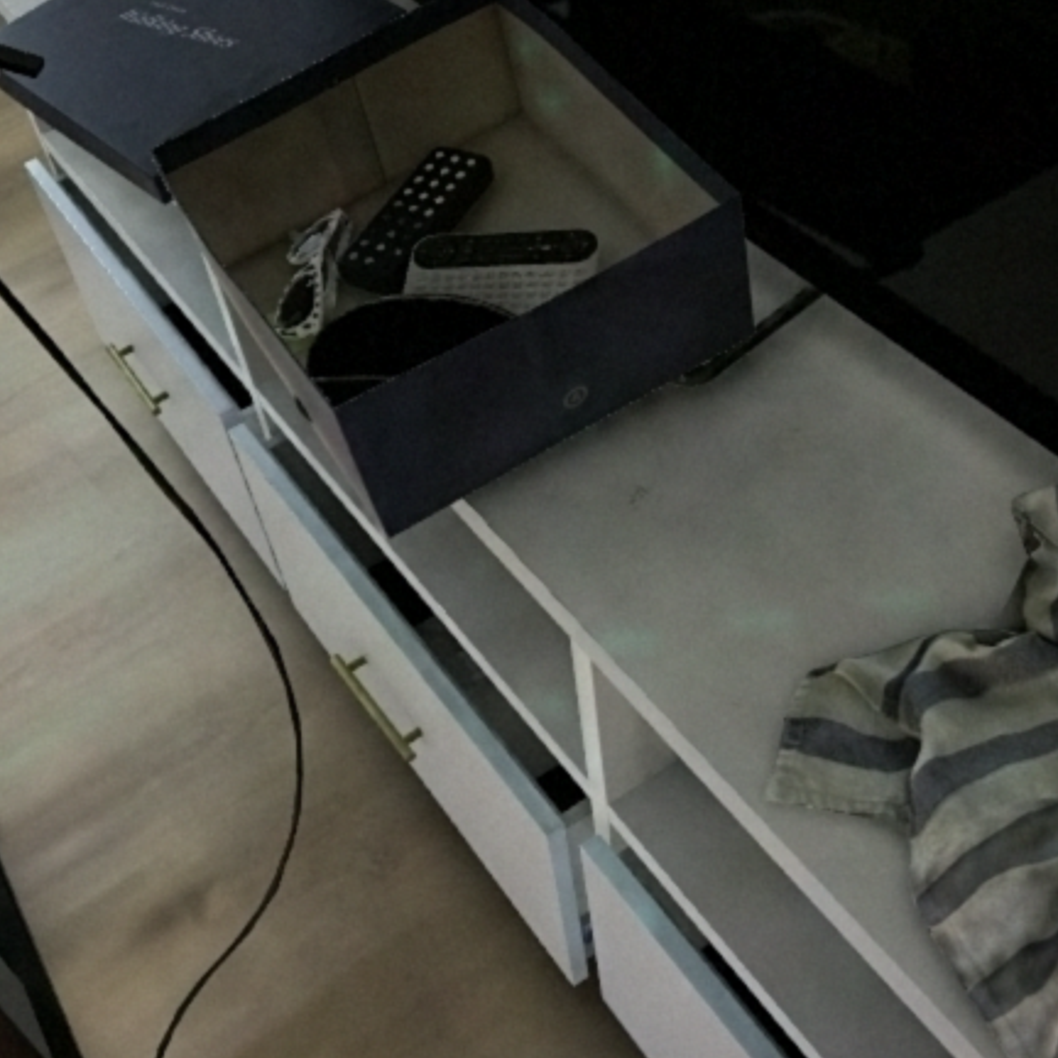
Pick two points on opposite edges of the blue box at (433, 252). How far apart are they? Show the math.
True size: about 28.5 cm
Endpoints: (262, 348), (663, 124)
Size in pixels = sqrt((663 - 262)^2 + (348 - 124)^2) = 459 px
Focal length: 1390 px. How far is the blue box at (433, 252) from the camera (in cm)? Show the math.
Depth = focal length * true size / size in pixels = 1390 * 28.5 / 459 = 86.3 cm
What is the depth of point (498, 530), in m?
0.840
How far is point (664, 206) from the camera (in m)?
0.904
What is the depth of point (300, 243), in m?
1.012
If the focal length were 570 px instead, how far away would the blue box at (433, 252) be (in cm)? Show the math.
Depth = focal length * true size / size in pixels = 570 * 28.5 / 459 = 35.4 cm
